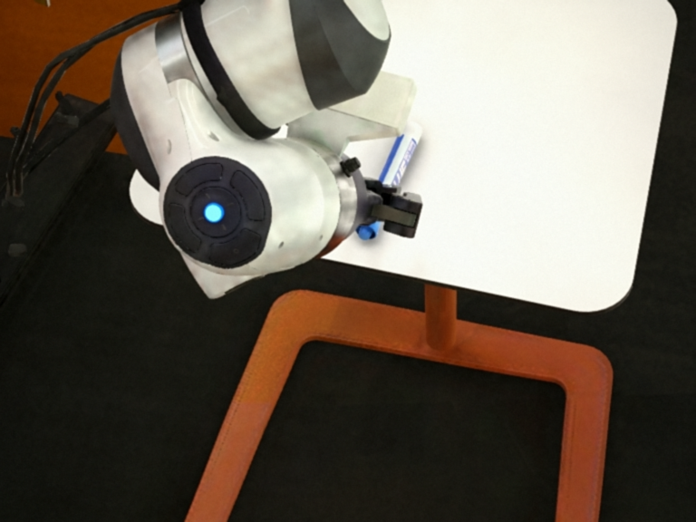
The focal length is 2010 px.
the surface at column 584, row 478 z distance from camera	2.21m
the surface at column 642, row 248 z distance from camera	2.40m
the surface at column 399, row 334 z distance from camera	2.32m
